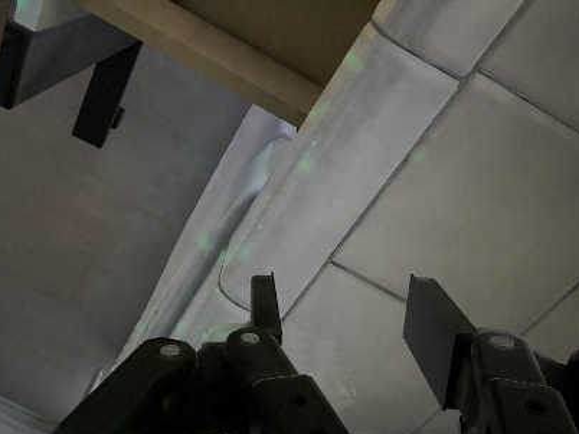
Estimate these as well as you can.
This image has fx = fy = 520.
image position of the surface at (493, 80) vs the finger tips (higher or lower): higher
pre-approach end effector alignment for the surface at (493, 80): right: 7 cm / up: 6 cm
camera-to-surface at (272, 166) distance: 38 cm
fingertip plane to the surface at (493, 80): 9 cm
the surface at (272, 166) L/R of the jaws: left
